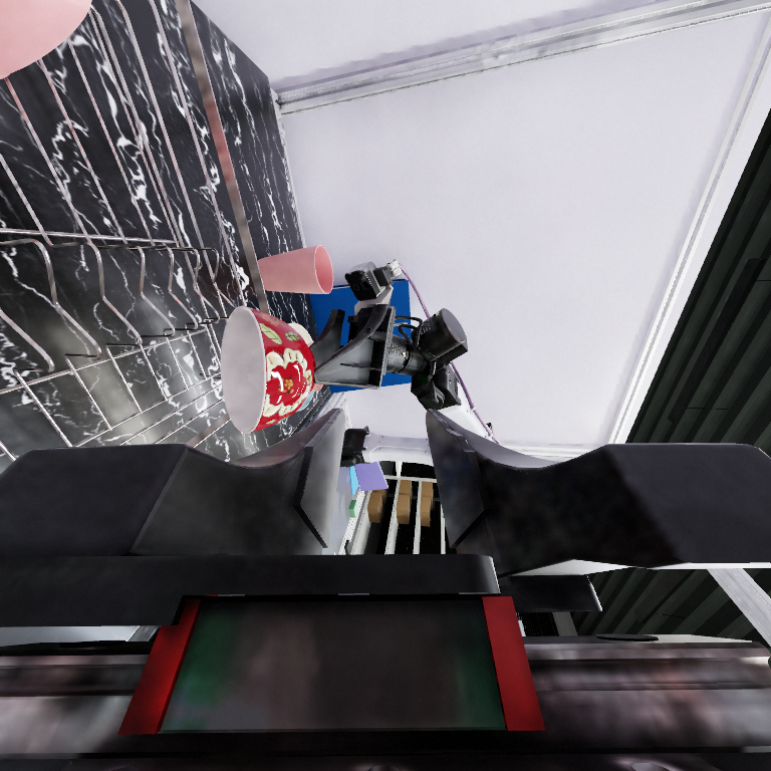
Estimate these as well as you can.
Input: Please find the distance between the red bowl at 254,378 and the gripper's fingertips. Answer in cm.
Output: 21.9
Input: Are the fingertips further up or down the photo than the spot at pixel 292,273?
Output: Down.
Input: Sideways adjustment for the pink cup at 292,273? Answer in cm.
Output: 16.5 to the left
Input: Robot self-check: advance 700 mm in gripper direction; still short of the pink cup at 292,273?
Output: No.
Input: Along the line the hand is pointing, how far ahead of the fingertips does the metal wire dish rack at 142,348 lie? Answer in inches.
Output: 5.2
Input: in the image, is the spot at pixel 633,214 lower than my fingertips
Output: No.
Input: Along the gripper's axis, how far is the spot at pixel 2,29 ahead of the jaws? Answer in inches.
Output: 7.0
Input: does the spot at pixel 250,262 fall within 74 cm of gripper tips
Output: Yes.
